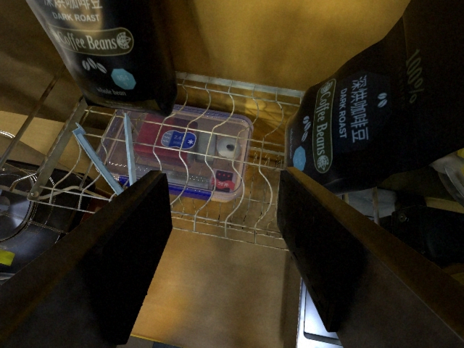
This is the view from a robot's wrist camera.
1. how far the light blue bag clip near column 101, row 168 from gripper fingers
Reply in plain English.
23.9 cm, roughly.
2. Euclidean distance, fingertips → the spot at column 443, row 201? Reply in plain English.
Something like 39.0 cm.
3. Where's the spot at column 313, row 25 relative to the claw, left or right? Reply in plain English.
Right for the spot at column 313, row 25.
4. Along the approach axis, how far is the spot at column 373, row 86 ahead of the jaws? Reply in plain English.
About 9.4 cm.
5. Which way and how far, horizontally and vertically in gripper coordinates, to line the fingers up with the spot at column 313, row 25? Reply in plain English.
Aligning the claw with the spot at column 313, row 25 in the end effector's frame takes 10.5 cm to the right and 12.2 cm up.
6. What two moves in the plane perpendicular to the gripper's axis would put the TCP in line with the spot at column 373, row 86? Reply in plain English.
The alignment correction needed for the spot at column 373, row 86 in the gripper's frame is 11.7 cm to the right and 4.9 cm up.
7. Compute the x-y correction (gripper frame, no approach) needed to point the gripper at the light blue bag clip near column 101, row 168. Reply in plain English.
It's 15.1 cm to the left and 3.9 cm down in the gripper's frame.
